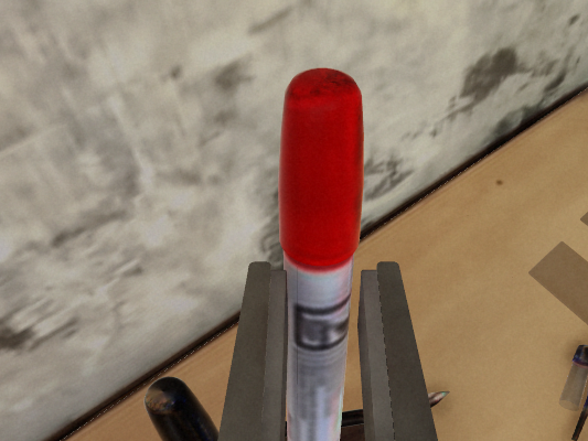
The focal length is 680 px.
What is the distance between the pen cap near (567, 398) and the translucent strip near (585, 291), measured point to point?
=> 2.5 in
Depth reading at the pen cap near (567, 398)?
=> 12.2 in
What distance separates the surface at (344, 300) from the surface at (300, 85)?
=> 2.0 in
